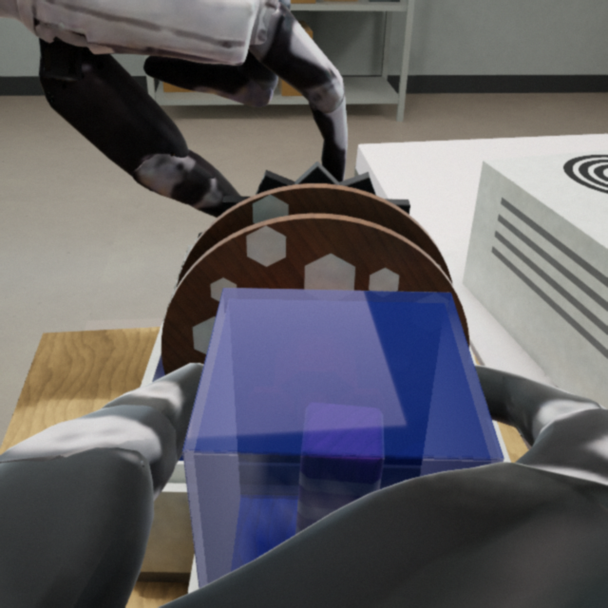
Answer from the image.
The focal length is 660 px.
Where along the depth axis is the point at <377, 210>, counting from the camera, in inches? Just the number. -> 9.5
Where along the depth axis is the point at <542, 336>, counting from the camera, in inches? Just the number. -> 13.5
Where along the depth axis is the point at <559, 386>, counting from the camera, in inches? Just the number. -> 13.1
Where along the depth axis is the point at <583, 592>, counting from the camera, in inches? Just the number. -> 2.4
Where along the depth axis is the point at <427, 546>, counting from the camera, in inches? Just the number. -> 2.3
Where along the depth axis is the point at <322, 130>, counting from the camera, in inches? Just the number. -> 10.6
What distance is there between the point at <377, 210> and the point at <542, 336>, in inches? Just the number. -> 5.9
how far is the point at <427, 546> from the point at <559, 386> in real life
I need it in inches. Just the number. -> 11.8
